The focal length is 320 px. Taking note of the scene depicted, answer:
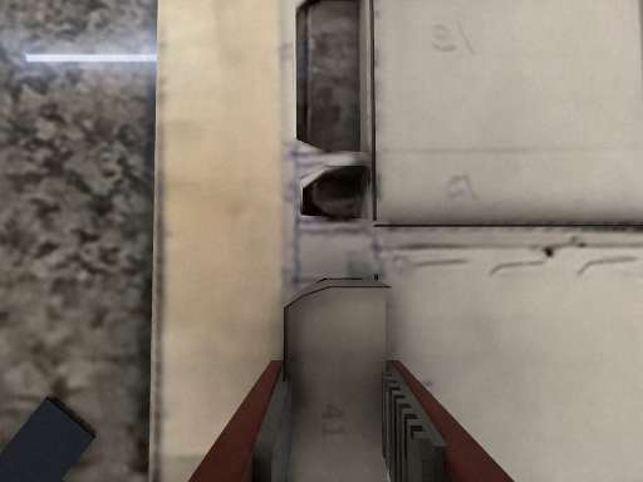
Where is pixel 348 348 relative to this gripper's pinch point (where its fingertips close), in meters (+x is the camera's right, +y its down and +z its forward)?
(0.003, -0.016, -0.007)

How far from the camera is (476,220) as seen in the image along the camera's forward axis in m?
0.108

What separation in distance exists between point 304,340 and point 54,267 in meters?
0.110

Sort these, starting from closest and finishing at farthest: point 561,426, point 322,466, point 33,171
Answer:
point 322,466 → point 561,426 → point 33,171

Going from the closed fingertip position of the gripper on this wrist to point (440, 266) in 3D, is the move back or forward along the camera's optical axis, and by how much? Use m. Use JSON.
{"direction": "forward", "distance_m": 0.019}

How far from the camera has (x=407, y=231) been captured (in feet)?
0.352

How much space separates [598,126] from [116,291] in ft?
0.606

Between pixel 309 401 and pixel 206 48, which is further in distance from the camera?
pixel 206 48

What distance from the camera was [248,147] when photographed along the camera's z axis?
108 millimetres

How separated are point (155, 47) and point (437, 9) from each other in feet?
0.357

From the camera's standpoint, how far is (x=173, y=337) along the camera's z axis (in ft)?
0.346

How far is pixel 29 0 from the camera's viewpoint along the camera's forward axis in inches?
5.08

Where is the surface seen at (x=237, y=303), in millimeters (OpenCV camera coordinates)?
(-28, 21, 106)

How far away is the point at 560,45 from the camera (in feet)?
0.363

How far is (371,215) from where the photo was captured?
108 mm

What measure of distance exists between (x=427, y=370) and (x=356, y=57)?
0.398 feet

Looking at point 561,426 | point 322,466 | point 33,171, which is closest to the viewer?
point 322,466

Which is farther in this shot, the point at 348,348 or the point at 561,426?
the point at 561,426

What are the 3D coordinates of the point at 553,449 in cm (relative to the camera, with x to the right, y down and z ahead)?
(7.6, 6.8, 10.4)

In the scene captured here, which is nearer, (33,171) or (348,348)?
(348,348)

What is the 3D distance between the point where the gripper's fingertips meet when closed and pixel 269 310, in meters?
0.034

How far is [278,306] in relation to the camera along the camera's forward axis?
0.348 ft

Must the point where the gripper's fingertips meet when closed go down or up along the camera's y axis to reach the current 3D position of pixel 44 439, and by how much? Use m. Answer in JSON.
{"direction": "down", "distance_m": 0.031}

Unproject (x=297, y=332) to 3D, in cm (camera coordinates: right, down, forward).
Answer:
(-0.6, 2.3, 8.1)

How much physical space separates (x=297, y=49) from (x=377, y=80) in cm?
4.1

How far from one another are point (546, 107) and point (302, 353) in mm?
114

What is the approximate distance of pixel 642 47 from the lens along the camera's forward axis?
0.363 feet
